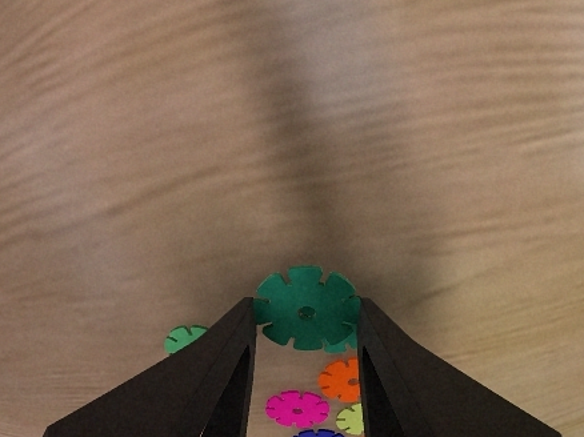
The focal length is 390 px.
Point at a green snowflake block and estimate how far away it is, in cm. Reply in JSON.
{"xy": [336, 311], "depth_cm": 11.3}
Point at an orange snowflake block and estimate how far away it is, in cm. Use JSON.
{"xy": [338, 381], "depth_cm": 17.0}
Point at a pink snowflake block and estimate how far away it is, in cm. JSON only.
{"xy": [283, 405], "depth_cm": 18.1}
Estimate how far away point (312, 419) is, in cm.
18.6
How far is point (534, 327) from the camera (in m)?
0.157
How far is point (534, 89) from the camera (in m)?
0.107
